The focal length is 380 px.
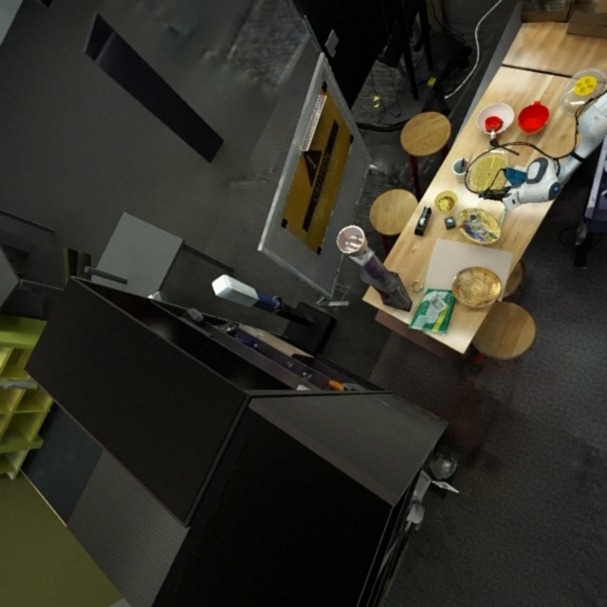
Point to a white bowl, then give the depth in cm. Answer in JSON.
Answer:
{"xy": [501, 110], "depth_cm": 202.8}

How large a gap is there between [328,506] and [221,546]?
12.53 inches

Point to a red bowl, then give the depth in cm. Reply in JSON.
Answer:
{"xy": [529, 120], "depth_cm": 199.8}

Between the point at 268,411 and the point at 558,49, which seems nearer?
the point at 268,411

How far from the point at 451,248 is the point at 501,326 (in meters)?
0.536

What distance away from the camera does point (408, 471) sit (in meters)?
1.049

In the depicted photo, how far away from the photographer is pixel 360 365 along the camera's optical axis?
3070 mm

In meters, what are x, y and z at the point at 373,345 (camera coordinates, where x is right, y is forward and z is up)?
(0.562, 3.064, -0.340)

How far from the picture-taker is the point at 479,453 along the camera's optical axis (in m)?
2.598

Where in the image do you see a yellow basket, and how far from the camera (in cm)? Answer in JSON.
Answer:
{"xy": [460, 221], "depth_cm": 201.0}

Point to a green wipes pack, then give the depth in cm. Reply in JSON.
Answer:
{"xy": [431, 320], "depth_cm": 194.8}

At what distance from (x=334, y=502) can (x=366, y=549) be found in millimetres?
114

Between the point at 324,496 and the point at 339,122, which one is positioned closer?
the point at 324,496

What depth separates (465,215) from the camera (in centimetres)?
203.5

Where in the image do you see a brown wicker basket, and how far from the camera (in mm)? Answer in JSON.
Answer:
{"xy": [471, 272], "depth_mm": 1932}

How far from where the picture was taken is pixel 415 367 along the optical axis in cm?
290.1

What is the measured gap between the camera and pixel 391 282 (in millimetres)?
1664

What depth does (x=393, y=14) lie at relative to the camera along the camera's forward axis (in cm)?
264.6

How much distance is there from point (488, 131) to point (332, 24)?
1.084m

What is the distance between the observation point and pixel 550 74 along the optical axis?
2.018m

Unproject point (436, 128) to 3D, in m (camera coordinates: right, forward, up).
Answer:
(0.889, 2.534, 1.167)

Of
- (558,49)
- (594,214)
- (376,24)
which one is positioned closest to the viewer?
(594,214)
